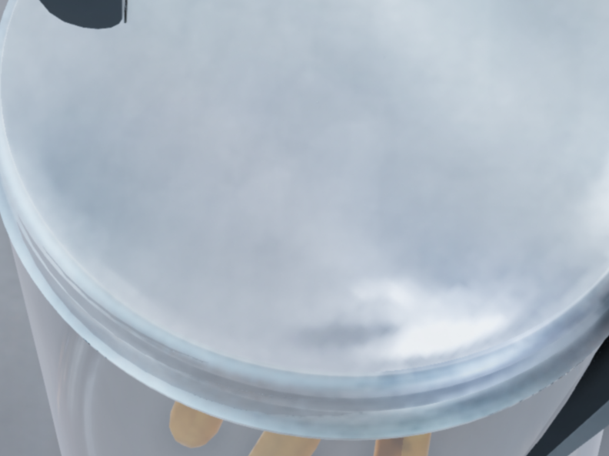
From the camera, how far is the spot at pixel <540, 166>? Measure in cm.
About 31 centimetres
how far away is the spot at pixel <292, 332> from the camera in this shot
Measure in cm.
About 30 centimetres
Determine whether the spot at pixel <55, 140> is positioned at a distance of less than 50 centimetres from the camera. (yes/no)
Yes
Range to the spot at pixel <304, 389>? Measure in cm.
About 30 centimetres
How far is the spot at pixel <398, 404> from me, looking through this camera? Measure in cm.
About 30 centimetres
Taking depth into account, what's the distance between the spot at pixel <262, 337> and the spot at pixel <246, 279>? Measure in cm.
About 1 centimetre
